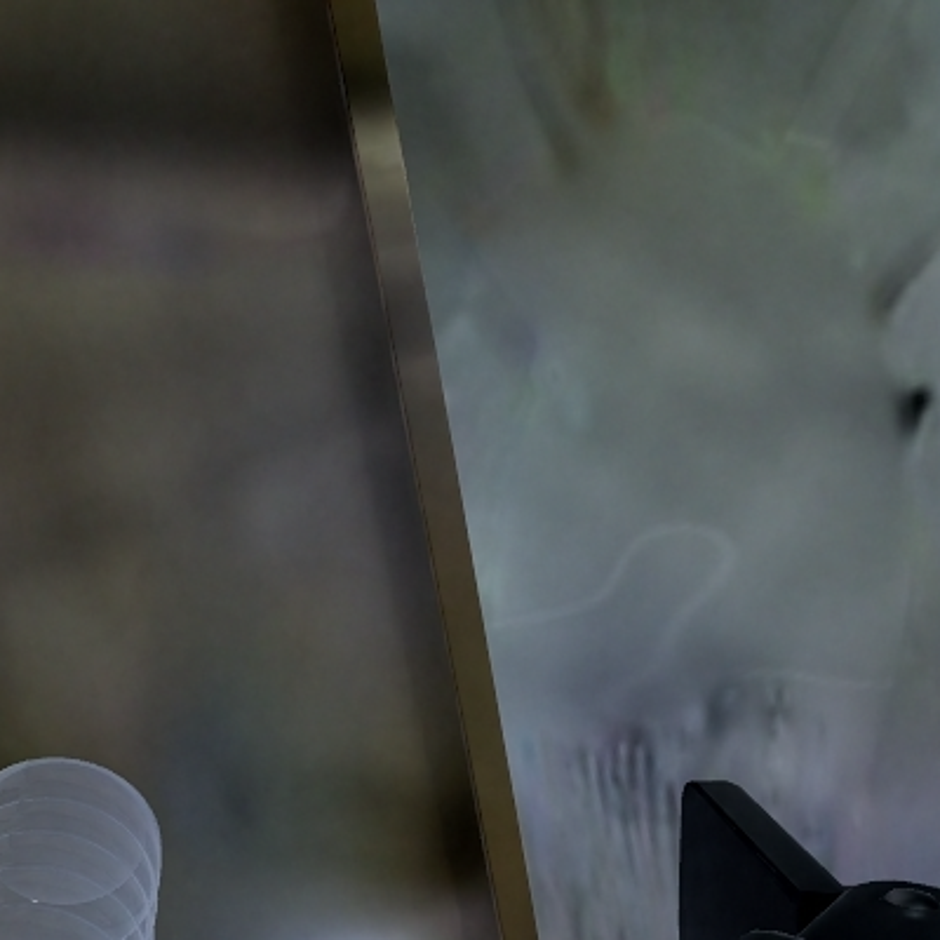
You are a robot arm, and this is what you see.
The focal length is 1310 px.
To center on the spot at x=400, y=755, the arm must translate right.
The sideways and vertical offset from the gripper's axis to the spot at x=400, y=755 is 2.8 cm right and 5.8 cm down.
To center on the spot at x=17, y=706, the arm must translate left.
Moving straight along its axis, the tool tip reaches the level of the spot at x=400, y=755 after 22.4 cm.
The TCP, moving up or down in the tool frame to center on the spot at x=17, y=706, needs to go 4.1 cm down.
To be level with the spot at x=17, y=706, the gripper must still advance 21.5 cm.
